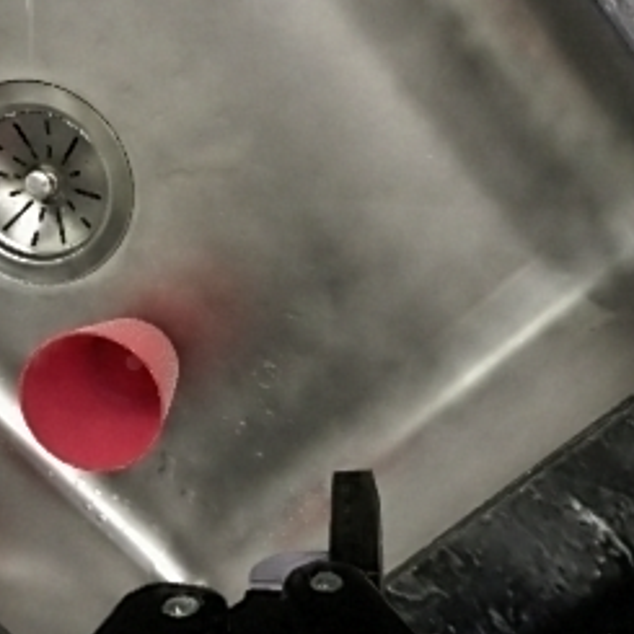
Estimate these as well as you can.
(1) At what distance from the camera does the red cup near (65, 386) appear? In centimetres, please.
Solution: 53.3 cm.
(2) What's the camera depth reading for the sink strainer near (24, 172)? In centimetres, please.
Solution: 56.6 cm.
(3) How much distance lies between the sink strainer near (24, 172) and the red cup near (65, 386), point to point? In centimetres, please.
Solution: 13.4 cm.
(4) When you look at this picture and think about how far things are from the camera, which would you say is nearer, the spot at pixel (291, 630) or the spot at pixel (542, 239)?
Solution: The spot at pixel (291, 630).
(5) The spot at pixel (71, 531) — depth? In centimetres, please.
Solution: 55.8 cm.
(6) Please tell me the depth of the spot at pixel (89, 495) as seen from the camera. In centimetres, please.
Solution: 57.7 cm.
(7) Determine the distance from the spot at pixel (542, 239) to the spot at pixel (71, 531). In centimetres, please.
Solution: 33.3 cm.
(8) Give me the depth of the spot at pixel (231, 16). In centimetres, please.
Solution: 51.5 cm.
